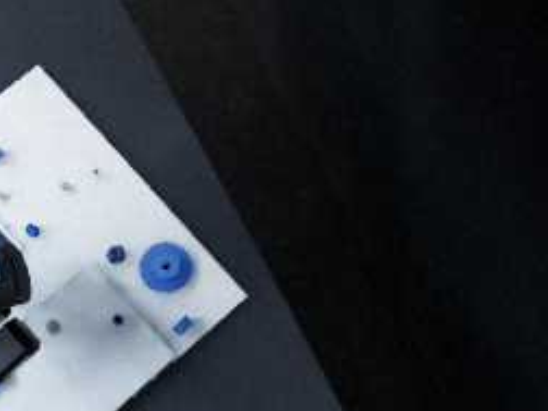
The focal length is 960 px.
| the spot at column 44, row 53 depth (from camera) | 1.20 m |
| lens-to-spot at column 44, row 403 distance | 1.10 m |
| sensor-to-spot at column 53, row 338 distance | 1.10 m |
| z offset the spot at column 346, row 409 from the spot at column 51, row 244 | 0.85 m |
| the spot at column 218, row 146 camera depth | 2.10 m |
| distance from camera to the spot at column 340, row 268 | 2.06 m |
